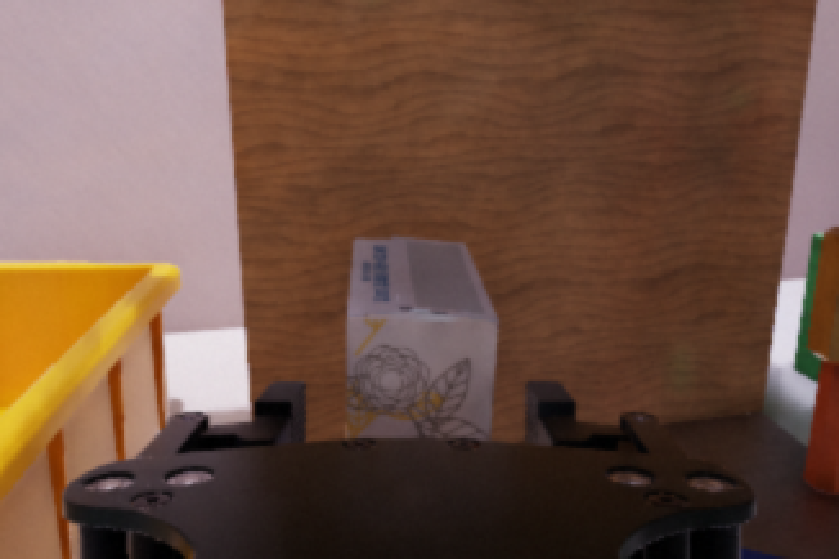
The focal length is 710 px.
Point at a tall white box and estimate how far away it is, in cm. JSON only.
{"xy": [402, 292], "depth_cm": 16.9}
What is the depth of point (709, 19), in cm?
26.0
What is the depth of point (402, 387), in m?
0.162
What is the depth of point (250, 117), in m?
0.234
